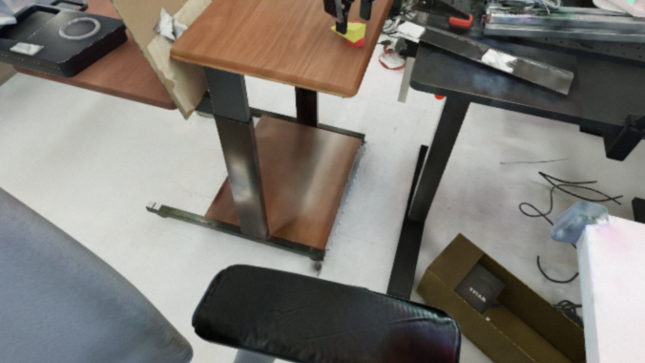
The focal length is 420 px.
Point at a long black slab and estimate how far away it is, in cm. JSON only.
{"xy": [525, 65], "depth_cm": 66.8}
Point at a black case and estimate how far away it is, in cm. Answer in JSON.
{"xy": [62, 41], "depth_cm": 90.3}
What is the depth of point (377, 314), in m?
0.399
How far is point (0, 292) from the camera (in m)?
0.339
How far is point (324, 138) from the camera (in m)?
1.578
